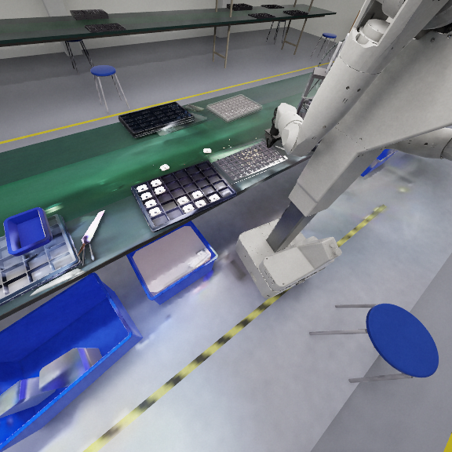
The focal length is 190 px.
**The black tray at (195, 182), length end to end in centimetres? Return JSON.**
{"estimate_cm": 47.1}

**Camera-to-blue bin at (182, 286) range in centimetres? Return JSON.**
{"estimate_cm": 134.6}

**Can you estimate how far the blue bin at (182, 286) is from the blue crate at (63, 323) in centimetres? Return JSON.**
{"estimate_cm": 79.9}

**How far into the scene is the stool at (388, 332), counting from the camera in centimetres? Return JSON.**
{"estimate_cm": 94.0}

